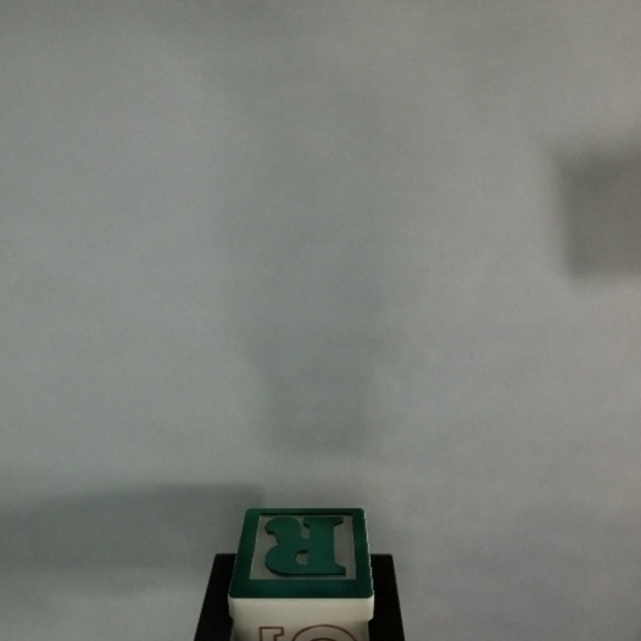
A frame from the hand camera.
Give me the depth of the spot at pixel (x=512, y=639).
about 176 millimetres

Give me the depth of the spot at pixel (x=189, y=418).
about 153 millimetres

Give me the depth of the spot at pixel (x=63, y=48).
about 126 millimetres

